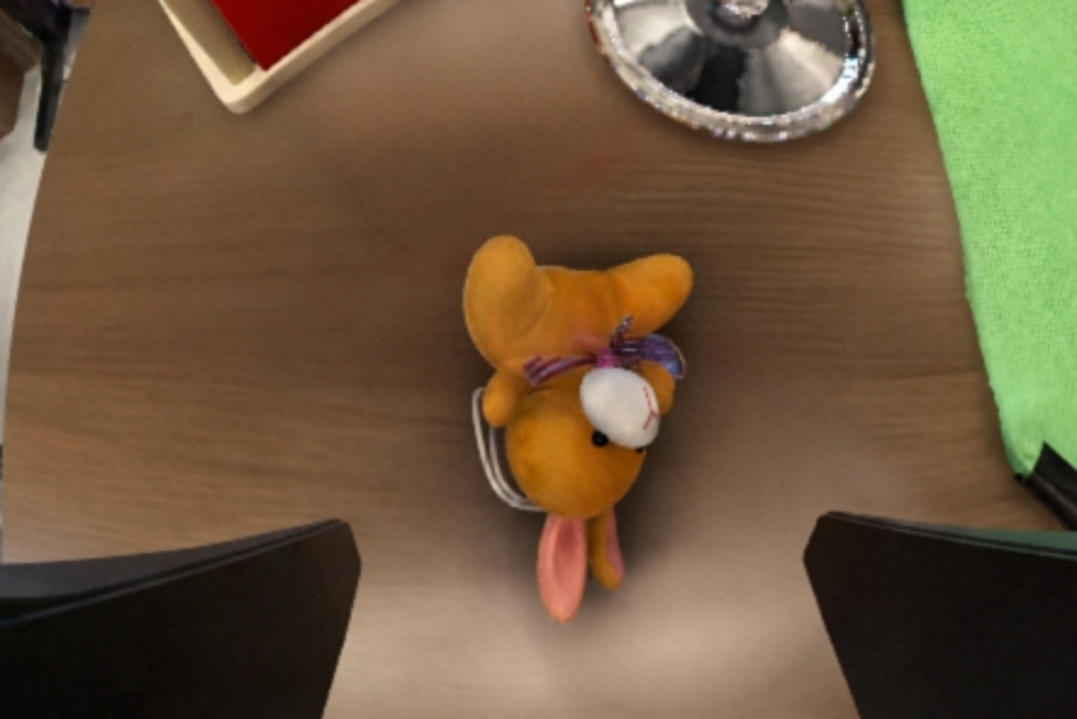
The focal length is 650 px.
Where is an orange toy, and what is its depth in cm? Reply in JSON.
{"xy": [576, 376], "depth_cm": 14.7}
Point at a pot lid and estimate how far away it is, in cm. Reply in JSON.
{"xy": [724, 42], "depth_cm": 18.4}
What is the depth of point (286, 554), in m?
0.07
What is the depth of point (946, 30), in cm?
18.7
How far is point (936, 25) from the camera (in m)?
0.19
